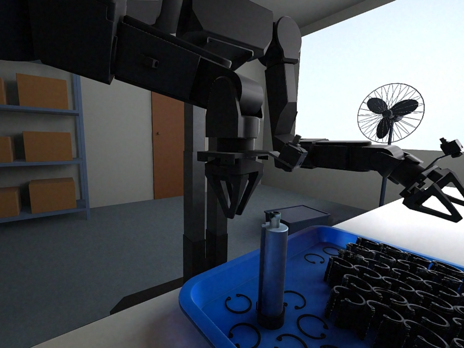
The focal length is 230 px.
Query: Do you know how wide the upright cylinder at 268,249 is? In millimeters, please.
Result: 31
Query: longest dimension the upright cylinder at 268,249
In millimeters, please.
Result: 125
